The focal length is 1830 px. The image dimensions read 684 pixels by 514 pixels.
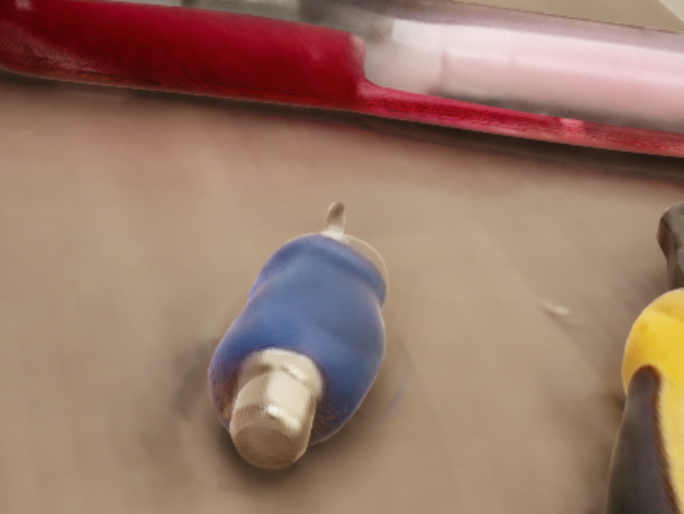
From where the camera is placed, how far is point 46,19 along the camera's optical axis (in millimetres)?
448

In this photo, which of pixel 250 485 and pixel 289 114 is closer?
pixel 250 485

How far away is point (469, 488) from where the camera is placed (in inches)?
12.96

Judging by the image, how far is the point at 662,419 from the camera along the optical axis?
12.52 inches

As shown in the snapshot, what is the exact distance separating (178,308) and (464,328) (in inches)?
2.34

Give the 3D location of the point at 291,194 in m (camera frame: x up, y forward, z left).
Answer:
(0.015, 0.429, 0.012)

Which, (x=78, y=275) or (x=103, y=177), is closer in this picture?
(x=78, y=275)

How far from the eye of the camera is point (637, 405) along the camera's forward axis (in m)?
0.326

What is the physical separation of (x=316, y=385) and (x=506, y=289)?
0.292ft

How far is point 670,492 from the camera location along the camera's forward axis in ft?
0.975

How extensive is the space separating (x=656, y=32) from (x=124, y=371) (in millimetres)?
193

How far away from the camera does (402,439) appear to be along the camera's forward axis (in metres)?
0.341

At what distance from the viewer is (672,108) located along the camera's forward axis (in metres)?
0.476

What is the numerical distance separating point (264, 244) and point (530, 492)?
0.335 feet

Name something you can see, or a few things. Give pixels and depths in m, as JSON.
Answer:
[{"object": "blue cylinder", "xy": [277, 367], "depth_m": 0.318}]

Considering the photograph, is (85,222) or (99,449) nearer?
(99,449)

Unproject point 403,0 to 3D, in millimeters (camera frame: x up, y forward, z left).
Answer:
(68, 485, -16)

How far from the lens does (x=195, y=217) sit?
41.4 cm
